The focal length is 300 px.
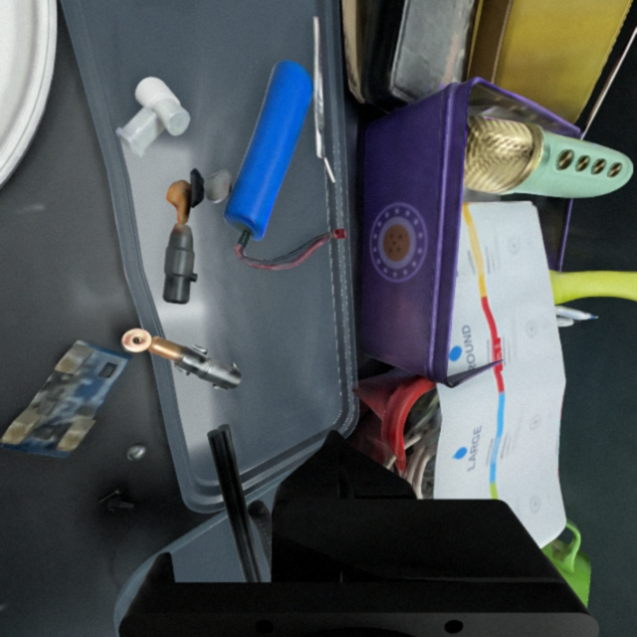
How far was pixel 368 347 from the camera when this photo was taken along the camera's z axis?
176 mm

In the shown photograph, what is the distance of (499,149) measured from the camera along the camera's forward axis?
14.2 centimetres

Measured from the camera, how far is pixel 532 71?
6.30 inches

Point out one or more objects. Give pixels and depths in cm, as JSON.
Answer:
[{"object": "mint green microphone", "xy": [530, 160], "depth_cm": 14.6}, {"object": "small blue circuit board", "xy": [57, 436], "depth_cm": 10.3}, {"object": "purple box", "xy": [429, 185], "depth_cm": 13.0}, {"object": "metal fitting", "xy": [195, 362], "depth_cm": 11.3}, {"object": "thin black rod", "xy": [224, 443], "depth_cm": 12.6}, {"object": "blue cylindrical battery", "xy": [273, 128], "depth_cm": 11.2}]

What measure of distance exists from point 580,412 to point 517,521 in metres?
0.292

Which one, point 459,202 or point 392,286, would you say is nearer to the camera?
point 459,202

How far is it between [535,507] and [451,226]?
189mm

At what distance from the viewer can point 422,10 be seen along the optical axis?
128 mm

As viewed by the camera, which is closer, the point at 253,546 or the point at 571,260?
the point at 253,546

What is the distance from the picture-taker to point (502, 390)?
16.5cm

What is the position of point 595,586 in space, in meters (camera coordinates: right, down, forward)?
(0.277, 0.268, 0.297)

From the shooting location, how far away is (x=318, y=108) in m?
0.135

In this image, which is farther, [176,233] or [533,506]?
[533,506]

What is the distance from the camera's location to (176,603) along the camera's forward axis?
6.3 cm

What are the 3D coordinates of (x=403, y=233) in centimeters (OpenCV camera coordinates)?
(4.2, -4.2, 14.6)

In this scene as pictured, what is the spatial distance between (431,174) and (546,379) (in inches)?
5.65

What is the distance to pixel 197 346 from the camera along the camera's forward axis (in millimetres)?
116

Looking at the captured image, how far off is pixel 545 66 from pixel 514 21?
1.09 inches
